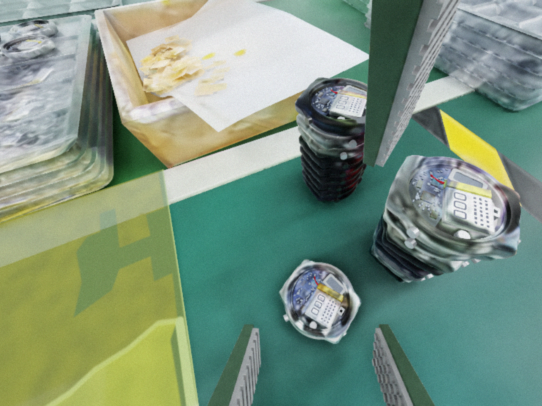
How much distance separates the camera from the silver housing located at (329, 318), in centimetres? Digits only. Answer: 12.5
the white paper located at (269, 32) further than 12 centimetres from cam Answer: Yes
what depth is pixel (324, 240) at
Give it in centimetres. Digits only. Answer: 16.2
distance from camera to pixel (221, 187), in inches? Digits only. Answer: 8.1
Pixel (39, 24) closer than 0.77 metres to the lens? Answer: Yes
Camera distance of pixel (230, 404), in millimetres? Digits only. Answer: 79
